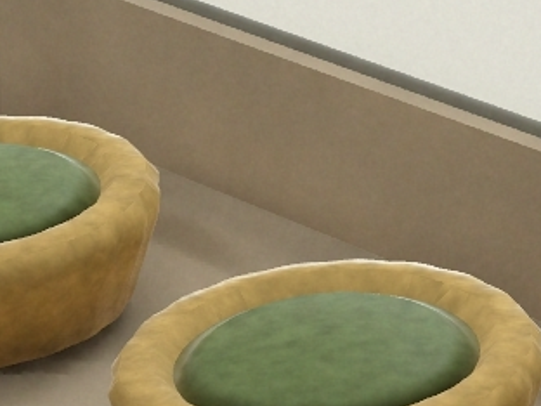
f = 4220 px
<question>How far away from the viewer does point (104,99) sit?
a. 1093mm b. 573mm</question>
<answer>b. 573mm</answer>
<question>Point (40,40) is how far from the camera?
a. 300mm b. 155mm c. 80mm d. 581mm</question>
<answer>d. 581mm</answer>
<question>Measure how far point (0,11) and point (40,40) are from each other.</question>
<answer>7mm</answer>
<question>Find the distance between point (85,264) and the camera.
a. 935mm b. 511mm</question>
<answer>b. 511mm</answer>
